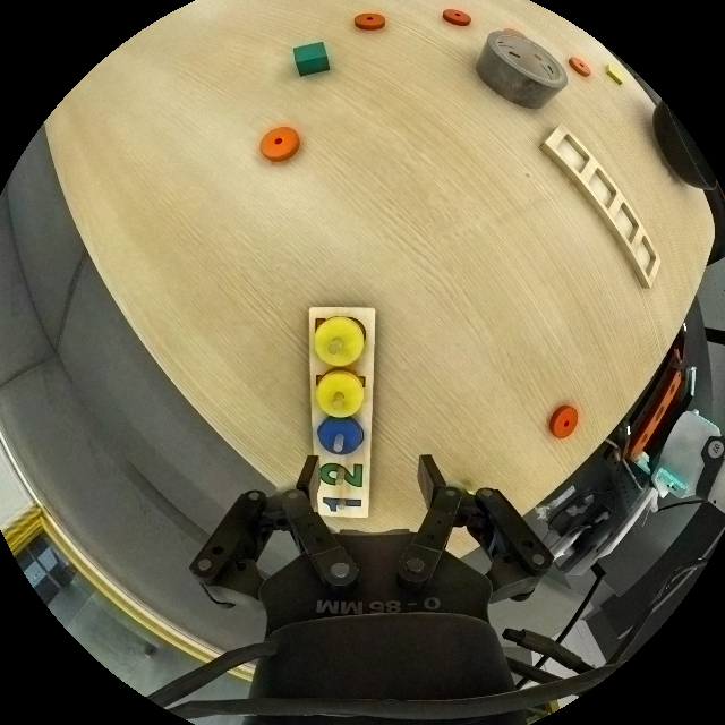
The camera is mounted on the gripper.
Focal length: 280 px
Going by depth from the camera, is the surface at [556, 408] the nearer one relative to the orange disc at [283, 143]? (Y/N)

N.

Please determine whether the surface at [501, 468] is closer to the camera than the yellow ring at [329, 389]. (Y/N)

N.

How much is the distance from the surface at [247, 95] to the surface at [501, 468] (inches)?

19.5 inches.

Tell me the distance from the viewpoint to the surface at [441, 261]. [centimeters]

21.7 centimeters.

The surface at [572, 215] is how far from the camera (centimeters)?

19.8 centimeters.

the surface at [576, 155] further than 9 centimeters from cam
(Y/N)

Y.

